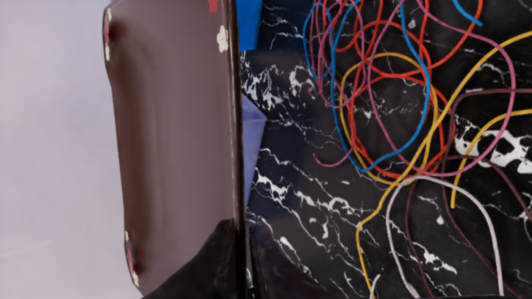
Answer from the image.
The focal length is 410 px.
[INFO] end effector to the red cable @ column 459, row 43 axial: 136 millimeters.
[INFO] gripper advance to level with the blue cable @ column 427, row 82: 130 millimeters.
[INFO] the pink cable @ column 321, row 48 lateral offset from the fingertips: Right by 55 millimeters.
[INFO] the blue cable @ column 427, row 82 left-right relation to gripper: Right.
